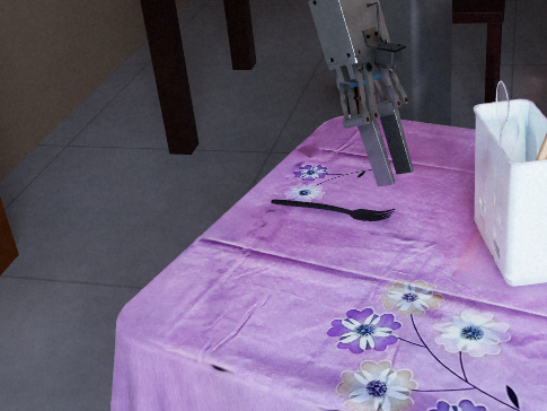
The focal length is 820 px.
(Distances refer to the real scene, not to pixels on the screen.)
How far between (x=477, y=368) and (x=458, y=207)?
30.8 centimetres

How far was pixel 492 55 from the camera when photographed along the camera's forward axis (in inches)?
103.04

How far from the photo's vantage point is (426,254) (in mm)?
985

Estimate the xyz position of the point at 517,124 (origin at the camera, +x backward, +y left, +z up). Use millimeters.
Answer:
(-968, -288, 95)

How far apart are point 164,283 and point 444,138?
1.660 feet

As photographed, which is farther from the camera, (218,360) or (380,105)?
(380,105)

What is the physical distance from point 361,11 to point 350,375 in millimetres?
403

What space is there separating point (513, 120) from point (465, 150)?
23.6 cm

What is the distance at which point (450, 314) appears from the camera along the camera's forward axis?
88.4cm

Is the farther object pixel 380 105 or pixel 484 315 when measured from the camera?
pixel 380 105

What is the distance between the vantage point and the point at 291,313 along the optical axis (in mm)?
915

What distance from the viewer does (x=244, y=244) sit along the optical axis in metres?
1.046

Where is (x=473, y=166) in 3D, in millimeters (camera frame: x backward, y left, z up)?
(-1157, -282, 55)

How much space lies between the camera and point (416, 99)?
1637 millimetres

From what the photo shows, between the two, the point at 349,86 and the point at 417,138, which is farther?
the point at 417,138

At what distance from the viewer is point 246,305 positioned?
0.936 m

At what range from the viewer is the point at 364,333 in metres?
0.872
